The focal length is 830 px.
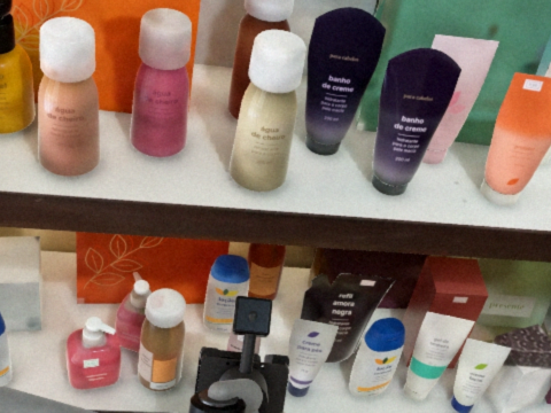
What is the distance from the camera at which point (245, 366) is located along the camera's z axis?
36.57 inches

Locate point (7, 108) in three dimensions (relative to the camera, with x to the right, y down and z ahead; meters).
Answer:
(-0.291, -0.106, 0.910)

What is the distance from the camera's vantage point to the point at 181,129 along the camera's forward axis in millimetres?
932

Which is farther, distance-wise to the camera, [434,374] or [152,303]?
[434,374]

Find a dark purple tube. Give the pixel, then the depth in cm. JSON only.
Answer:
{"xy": [404, 96], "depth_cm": 88.0}

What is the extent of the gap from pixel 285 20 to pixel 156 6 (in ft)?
0.475

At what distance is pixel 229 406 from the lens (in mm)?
840

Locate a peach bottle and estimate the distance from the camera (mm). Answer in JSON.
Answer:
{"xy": [56, 148], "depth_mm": 870}

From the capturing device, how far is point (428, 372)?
1.156 metres

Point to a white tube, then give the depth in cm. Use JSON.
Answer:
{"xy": [302, 348], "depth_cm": 112.2}

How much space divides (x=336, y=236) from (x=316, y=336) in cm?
22.1

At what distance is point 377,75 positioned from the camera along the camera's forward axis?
1000 mm

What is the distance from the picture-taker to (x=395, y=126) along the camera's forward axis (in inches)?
35.39

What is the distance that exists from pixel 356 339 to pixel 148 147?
0.464 m

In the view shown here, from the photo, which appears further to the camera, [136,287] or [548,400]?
[548,400]

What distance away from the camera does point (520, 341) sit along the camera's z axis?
1.181 m

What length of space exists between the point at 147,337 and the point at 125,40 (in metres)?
0.384

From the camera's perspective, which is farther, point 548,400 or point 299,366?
point 548,400

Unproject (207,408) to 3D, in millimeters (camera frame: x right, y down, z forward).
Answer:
(-68, 203, 832)

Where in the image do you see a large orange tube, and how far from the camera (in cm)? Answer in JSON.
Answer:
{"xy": [527, 126], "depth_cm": 90.8}

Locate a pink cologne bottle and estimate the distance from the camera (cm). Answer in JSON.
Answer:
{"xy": [160, 126], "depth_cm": 91.3}

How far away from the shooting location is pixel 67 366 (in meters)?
1.135
